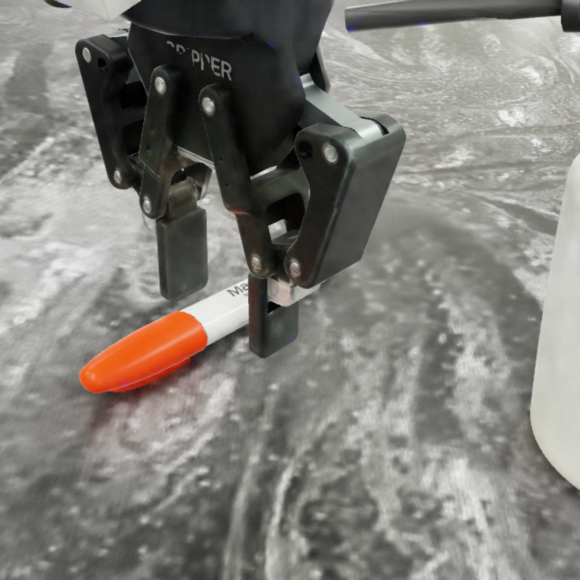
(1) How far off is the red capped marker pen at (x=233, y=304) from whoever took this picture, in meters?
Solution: The camera sees the red capped marker pen at (x=233, y=304) at a depth of 0.355 metres.
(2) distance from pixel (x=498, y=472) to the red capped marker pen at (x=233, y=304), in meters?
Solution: The 3D distance between pixel (x=498, y=472) and the red capped marker pen at (x=233, y=304) comes to 0.124 metres.
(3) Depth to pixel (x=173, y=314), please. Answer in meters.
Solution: The range from the camera to pixel (x=173, y=314) is 0.346 metres.
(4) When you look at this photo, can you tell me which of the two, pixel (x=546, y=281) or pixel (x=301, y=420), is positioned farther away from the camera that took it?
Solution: When pixel (x=546, y=281) and pixel (x=301, y=420) are compared by camera distance, the farther is pixel (x=546, y=281).
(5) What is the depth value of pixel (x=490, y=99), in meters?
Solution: Along the camera's viewing axis, pixel (x=490, y=99) is 0.601 metres out.
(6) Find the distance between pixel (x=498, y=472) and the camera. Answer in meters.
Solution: Relative to the camera, pixel (x=498, y=472) sits at a depth of 0.303 metres.
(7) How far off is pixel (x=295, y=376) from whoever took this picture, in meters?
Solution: The scene depth at pixel (x=295, y=376) is 0.343 metres.
